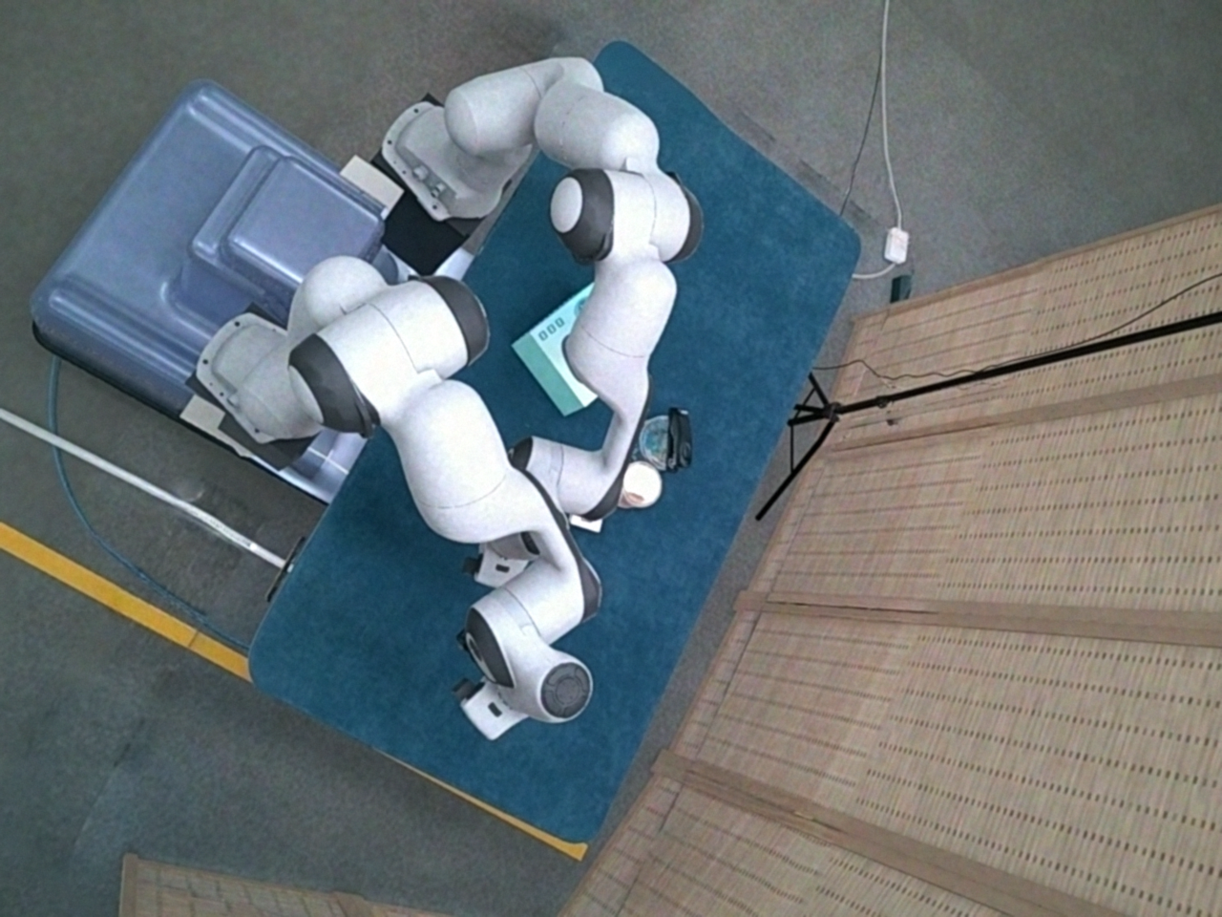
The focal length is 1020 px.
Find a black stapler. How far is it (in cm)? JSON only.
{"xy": [673, 463], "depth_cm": 186.6}
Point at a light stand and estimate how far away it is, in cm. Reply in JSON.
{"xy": [833, 413], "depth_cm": 260.5}
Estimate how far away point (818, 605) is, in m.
2.492
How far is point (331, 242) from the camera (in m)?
1.704
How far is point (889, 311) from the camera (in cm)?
292.1
